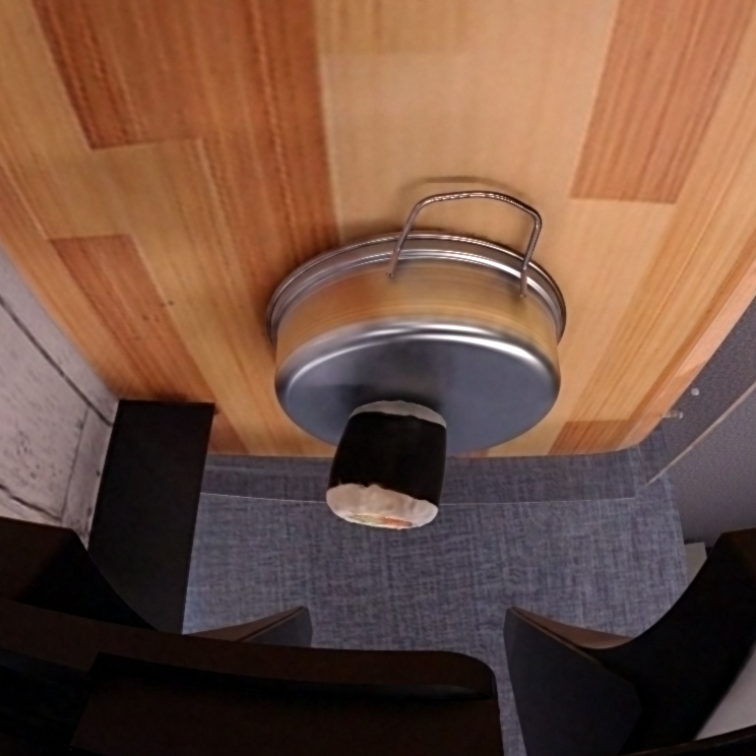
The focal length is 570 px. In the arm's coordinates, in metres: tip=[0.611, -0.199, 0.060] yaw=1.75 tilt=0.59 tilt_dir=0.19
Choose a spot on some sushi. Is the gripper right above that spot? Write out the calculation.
Sushi: pixel (373, 476)
Going straight down, the gripper lands at: (407, 524)
Offset right in the picture ≈ -0.009 m
Offset up in the picture ≈ 0.019 m
Picture right, in the arm's axes = (cos(yaw), sin(yaw)) = (cos(1.75), sin(1.75)) = (-0.178, 0.984)
Picture up, in the arm's axes = (-sin(yaw), cos(yaw)) = (-0.984, -0.178)
Move = offset right × picture right + offset up × picture up = -0.009 × (-0.178, 0.984) + 0.019 × (-0.984, -0.178) = (-0.017, -0.012) m
Target = tip + move = (0.611, -0.199) + (-0.017, -0.012) = (0.594, -0.211) m
Distance to move = √((-0.017)² + (-0.012)²) = 0.021 m
Lined up (within 0.02 m)? 0.021 ≥ 0.02, so no
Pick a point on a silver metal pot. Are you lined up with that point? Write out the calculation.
Silver metal pot: pixel (388, 319)
Going straight down, the gripper lands at: (407, 524)
Offset right in the picture ≈ -0.004 m
Offset up in the picture ≈ 0.053 m
Picture right, in the arm's axes = (cos(yaw), sin(yaw)) = (cos(1.75), sin(1.75)) = (-0.178, 0.984)
Picture up, in the arm's axes = (-sin(yaw), cos(yaw)) = (-0.984, -0.178)
Move = offset right × picture right + offset up × picture up = -0.004 × (-0.178, 0.984) + 0.053 × (-0.984, -0.178) = (-0.051, -0.013) m
Target = tip + move = (0.611, -0.199) + (-0.051, -0.013) = (0.560, -0.212) m
Distance to move = √((-0.051)² + (-0.013)²) = 0.053 m
Lined up (within 0.02 m)? 0.053 ≥ 0.02, so no
